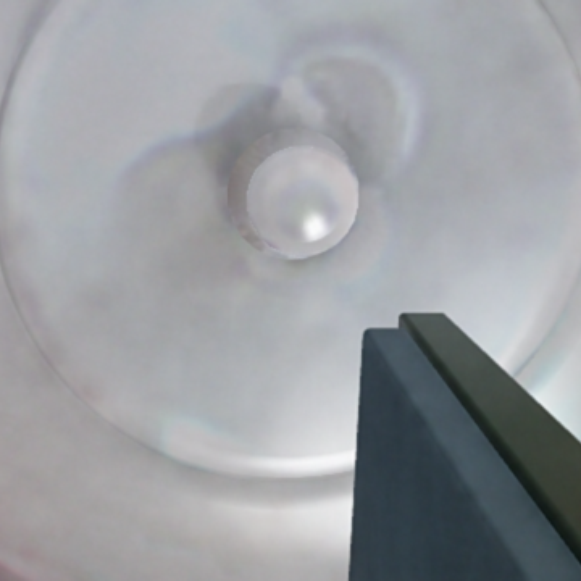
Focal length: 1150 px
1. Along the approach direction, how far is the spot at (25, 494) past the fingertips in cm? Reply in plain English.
6.4cm forward.
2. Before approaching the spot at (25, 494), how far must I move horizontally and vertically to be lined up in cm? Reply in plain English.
1.4cm left and 3.4cm down in the tool frame.
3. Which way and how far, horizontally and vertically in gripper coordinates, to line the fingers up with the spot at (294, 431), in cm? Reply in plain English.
Shift 2.3cm right and 2.2cm down.
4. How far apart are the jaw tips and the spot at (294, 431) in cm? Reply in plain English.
roughly 6.6cm
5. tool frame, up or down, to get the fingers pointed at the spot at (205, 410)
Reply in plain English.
The gripper should go down.
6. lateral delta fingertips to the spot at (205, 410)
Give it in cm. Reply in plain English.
About 1.1cm right, I think.
